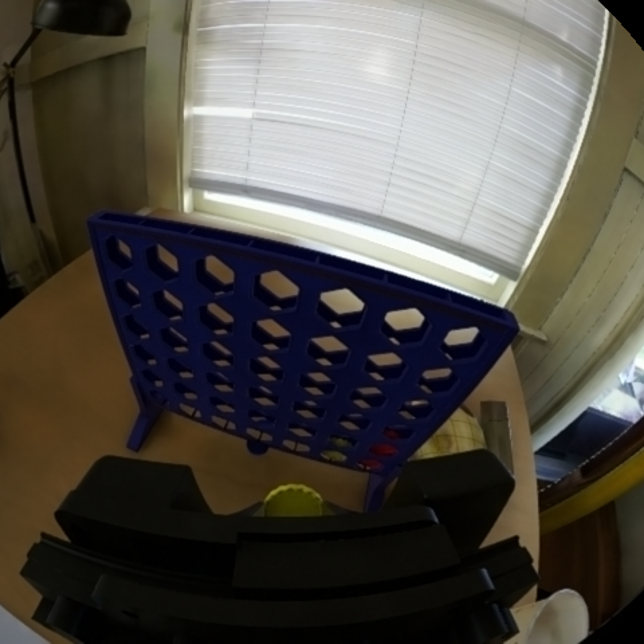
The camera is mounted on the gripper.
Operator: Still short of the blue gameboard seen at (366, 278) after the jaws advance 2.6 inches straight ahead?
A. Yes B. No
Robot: B
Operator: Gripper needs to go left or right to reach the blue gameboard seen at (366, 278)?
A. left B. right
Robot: B
